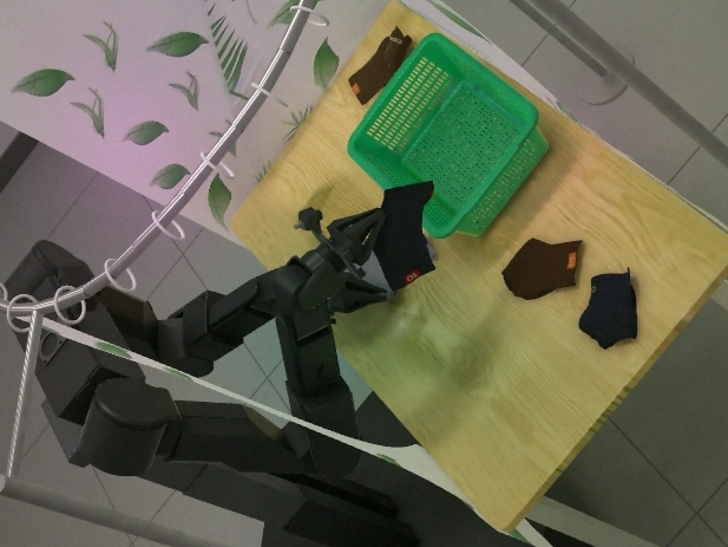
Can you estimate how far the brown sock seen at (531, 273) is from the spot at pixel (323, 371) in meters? 0.4 m
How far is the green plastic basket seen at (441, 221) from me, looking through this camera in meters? 2.6 m
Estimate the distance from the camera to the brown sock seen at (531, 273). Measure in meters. 2.5 m
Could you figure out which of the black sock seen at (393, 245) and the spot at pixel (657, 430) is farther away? The spot at pixel (657, 430)
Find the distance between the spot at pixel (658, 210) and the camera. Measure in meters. 2.4 m
